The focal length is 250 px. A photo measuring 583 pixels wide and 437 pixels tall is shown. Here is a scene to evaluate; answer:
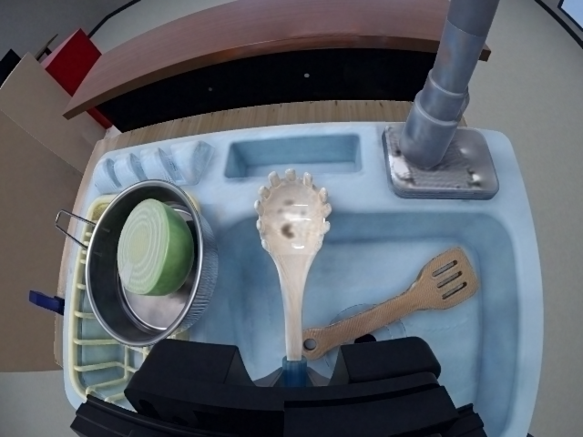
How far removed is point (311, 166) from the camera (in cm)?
20.6

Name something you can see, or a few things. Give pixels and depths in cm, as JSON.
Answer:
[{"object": "green toy vegetable", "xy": [152, 267], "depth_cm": 10.6}, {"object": "spaghetti spoon", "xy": [287, 228], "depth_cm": 13.8}, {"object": "brown wooden slotted spatula", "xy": [433, 294], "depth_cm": 16.7}, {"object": "yellow dish rack", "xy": [74, 328], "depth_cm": 14.8}]

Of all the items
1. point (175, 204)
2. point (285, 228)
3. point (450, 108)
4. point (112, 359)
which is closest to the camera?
point (450, 108)

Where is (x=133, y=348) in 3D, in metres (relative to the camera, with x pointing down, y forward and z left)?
(0.123, 0.185, 0.150)

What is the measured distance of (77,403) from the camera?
0.421 ft

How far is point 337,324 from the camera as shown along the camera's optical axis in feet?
0.569

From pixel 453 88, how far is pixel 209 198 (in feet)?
0.520

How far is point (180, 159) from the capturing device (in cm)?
16.1

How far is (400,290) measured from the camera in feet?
0.590

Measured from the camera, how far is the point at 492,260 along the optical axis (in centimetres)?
14.9

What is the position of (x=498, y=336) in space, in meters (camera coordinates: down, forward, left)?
(0.086, 0.126, -0.151)

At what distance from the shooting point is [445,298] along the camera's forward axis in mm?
164

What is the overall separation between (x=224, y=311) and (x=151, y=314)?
51mm

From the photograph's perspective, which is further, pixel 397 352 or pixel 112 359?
pixel 112 359

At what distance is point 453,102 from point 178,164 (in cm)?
17.0

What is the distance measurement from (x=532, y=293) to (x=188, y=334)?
0.226m

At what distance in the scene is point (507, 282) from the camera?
12.6cm

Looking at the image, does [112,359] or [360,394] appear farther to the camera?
[112,359]
